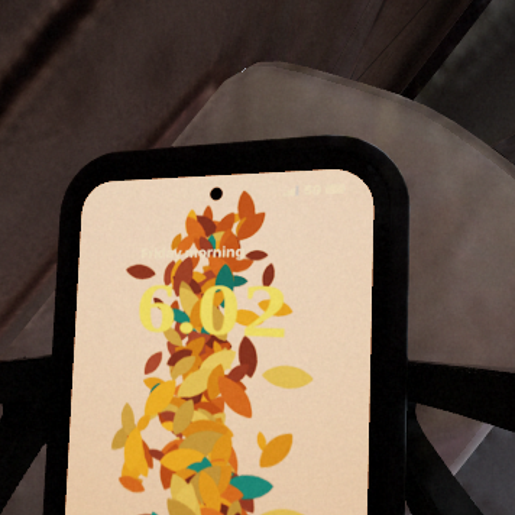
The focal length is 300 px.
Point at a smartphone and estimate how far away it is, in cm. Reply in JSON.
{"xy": [242, 489], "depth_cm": 6.6}
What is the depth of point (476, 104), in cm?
46.8
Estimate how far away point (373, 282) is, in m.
0.062
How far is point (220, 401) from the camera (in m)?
0.068
